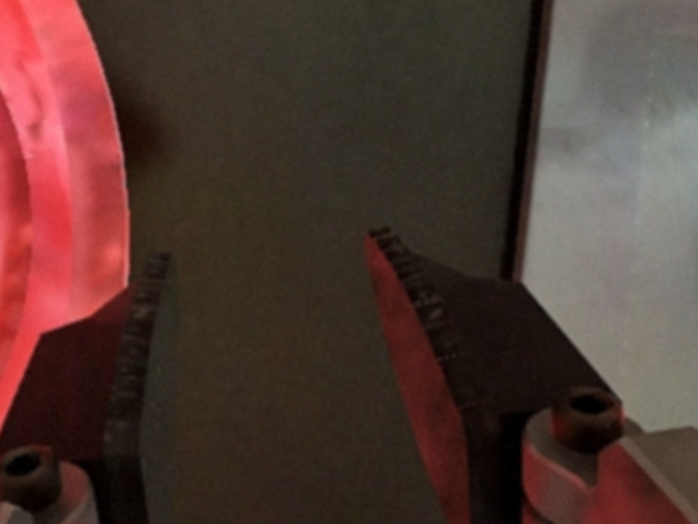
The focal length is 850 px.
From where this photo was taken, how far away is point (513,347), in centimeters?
9.2 centimeters
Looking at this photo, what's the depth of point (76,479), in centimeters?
7.2 centimeters
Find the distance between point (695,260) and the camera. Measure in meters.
0.211 meters
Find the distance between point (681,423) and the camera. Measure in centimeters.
21.1 centimeters
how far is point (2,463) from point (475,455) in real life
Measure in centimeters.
4.1 centimeters
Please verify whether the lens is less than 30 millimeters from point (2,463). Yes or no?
no
